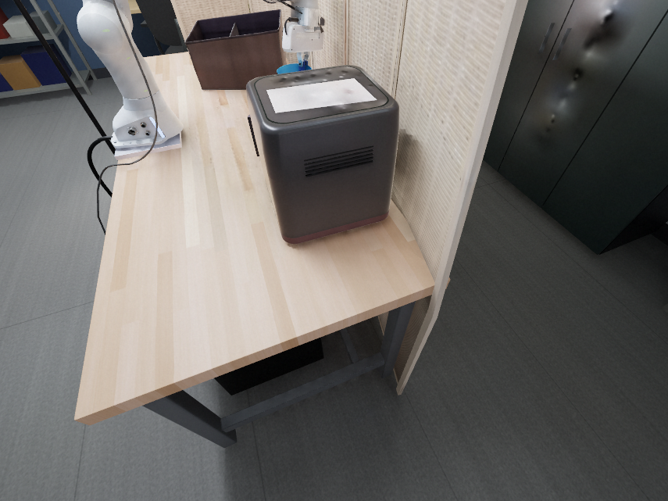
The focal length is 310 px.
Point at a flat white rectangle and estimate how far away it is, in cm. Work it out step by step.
Pixel: (297, 100)
Endpoints: (271, 101), (365, 89)
Size in the image = sqrt((365 - 271)^2 + (101 - 89)^2) = 95 px
Actual size: about 20.0 cm
Depth = focal length * actual size / size in the image = 310 * 20.0 / 95 = 65.3 cm
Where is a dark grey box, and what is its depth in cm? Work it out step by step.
Pixel: (341, 191)
Endpoints: (314, 68), (352, 228)
Size in the image = sqrt((352 - 314)^2 + (228 - 68)^2) = 164 px
Actual size: about 39.0 cm
Depth = focal length * actual size / size in the image = 310 * 39.0 / 164 = 73.7 cm
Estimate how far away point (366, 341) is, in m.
1.405
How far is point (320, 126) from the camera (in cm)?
57.3
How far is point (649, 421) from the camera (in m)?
1.191
